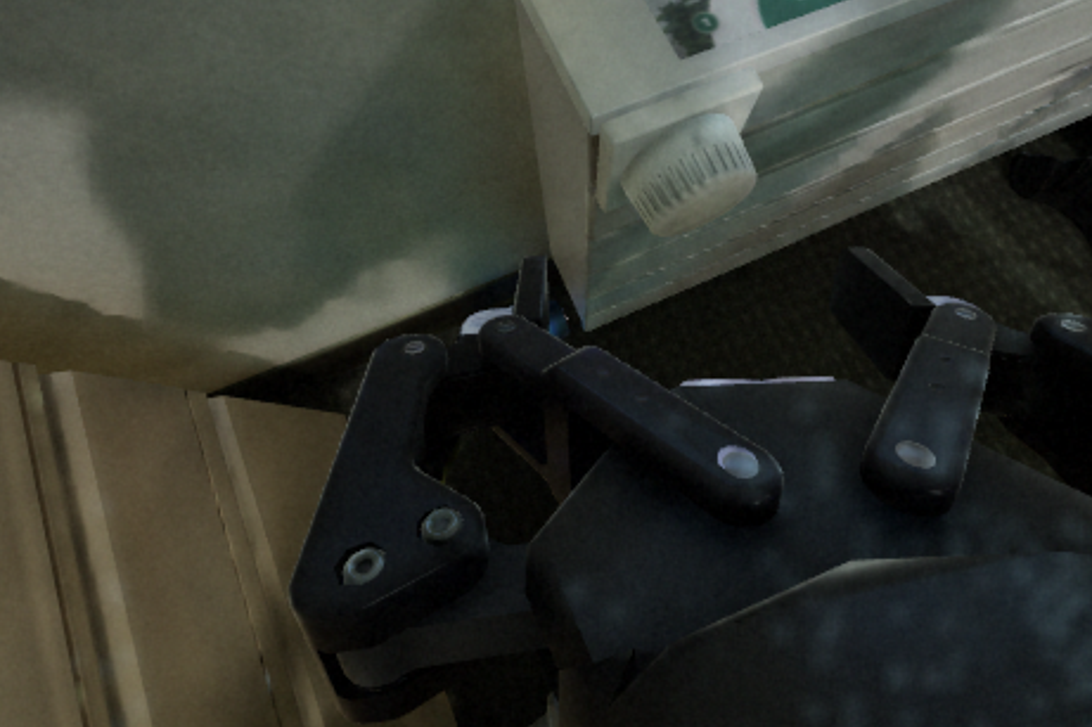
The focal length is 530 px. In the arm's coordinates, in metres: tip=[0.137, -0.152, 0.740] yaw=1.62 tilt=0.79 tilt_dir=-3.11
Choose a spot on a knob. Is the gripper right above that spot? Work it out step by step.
Knob: pixel (690, 171)
Where the gripper would land: (596, 412)
Error right in the image ≈ 0.019 m
Error up in the image ≈ 0.063 m
Image right, in the arm's axes = (cos(yaw), sin(yaw)) = (cos(1.62), sin(1.62)) = (-0.049, 0.999)
Image up, in the arm's axes = (-sin(yaw), cos(yaw)) = (-0.999, -0.049)
Move = error right × image right + error up × image up = 0.019 × (-0.049, 0.999) + 0.063 × (-0.999, -0.049) = (-0.064, 0.016) m
Goal = tip + move = (0.137, -0.152) + (-0.064, 0.016) = (0.073, -0.136) m
Distance to move = √((-0.064)² + 0.016²) = 0.066 m
Lined up (within 0.02 m)? 0.066 ≥ 0.02, so no
